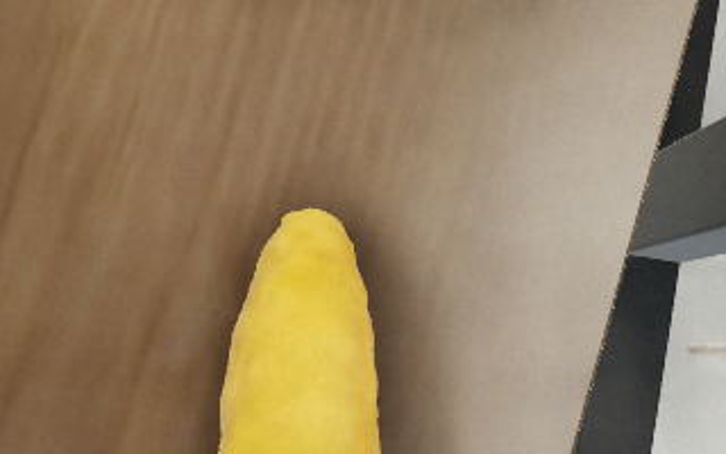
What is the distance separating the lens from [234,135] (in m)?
0.178

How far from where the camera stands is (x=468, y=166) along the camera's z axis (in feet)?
0.590

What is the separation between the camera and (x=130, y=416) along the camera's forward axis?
17.2 centimetres

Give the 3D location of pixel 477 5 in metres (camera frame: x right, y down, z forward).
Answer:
(0.020, -0.039, 0.183)

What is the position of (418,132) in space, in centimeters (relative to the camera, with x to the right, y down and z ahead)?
(1.0, -1.7, 18.0)

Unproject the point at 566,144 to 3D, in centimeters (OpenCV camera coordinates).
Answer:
(3.6, -1.5, 18.1)

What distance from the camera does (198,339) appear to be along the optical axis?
17.4cm

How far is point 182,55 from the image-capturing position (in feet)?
0.588

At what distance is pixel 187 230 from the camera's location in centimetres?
17.6

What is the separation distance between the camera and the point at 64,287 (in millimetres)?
174

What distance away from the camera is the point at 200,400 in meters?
0.173

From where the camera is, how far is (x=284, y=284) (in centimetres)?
15.8
